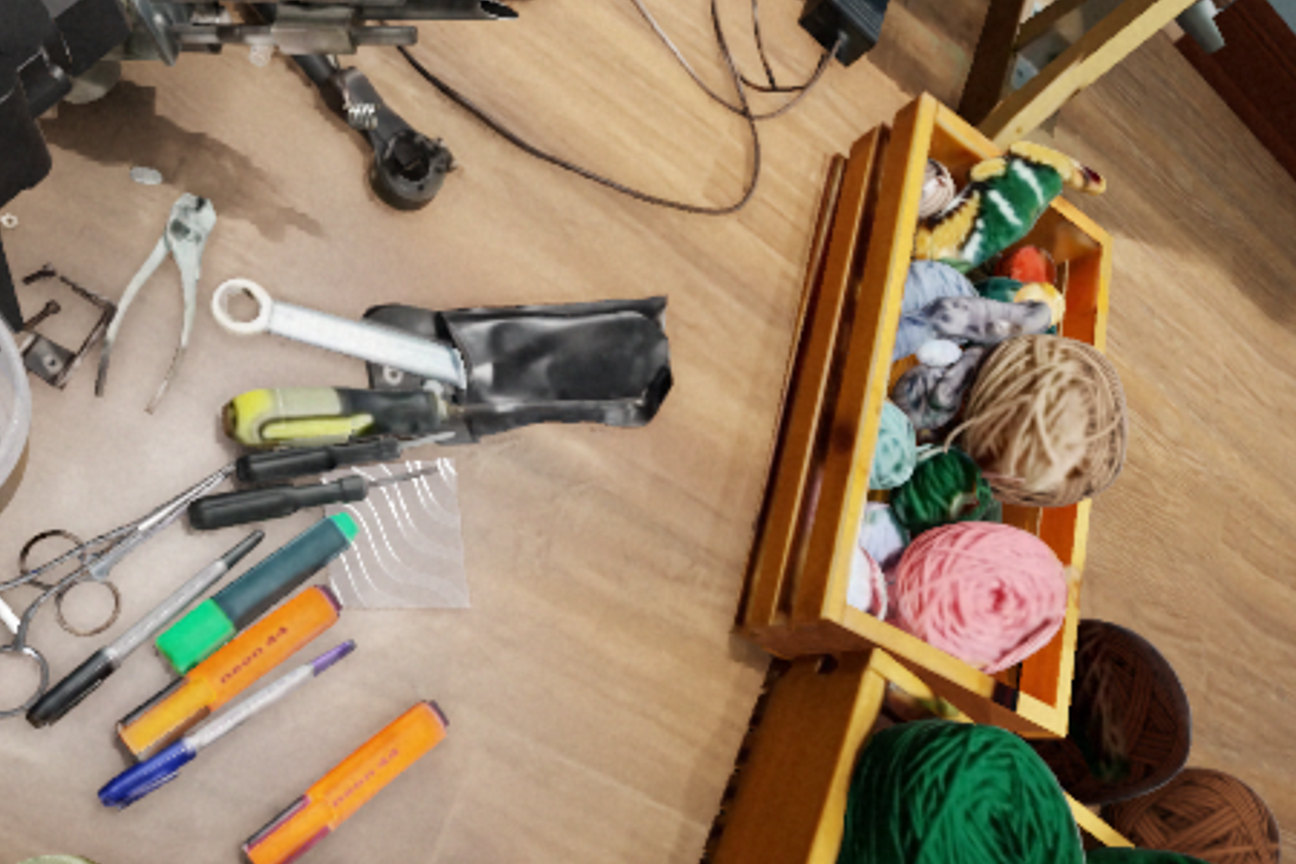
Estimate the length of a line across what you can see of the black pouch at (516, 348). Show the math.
True size ~ 7.9 cm
Edges: (515, 305), (519, 428)
Size in pixels = sqrt((519 - 515)**2 + (428 - 305)**2) = 123 px
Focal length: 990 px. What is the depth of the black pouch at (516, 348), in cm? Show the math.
Distance from the camera = focal length * true size / size in pixels = 990 * 7.9 / 123 = 63.6 cm
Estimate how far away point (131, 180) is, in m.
0.54
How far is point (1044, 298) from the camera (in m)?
0.73
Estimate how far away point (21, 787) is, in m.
0.45
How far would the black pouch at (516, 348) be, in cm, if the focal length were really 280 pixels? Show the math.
Distance from the camera = focal length * true size / size in pixels = 280 * 7.9 / 123 = 18.0 cm
